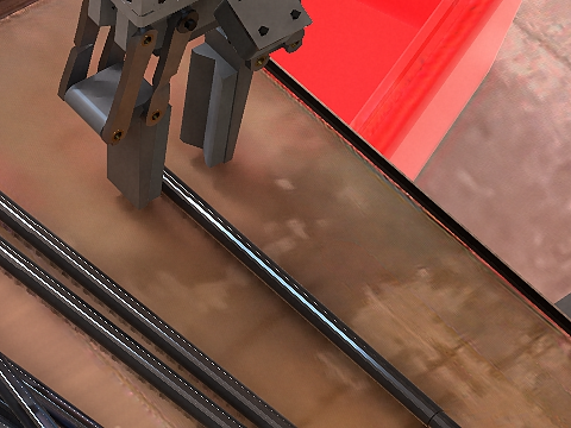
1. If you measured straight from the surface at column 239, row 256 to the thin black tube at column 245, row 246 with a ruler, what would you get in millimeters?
~5 mm
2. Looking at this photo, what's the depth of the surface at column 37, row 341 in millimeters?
~907 mm
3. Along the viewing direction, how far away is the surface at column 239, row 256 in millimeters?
~940 mm
